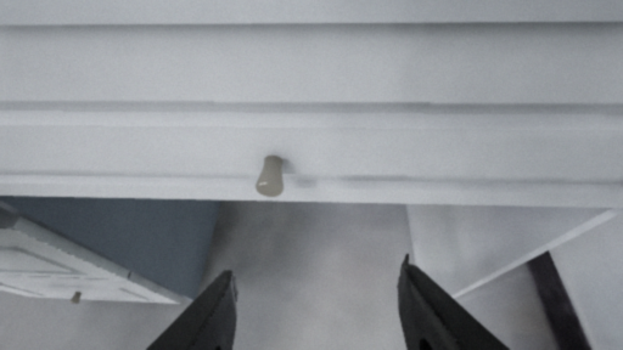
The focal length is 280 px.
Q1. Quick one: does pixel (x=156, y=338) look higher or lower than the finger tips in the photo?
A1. lower

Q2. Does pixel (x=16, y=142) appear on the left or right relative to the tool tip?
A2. left

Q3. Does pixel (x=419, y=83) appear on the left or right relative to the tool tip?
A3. right

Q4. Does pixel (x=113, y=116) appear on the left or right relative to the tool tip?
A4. left

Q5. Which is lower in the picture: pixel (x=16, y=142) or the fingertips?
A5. the fingertips

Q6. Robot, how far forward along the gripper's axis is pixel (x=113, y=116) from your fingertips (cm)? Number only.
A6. 10.3

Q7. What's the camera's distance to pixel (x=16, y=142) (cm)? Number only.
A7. 18.7

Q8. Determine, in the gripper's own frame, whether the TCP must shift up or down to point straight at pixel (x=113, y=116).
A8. up

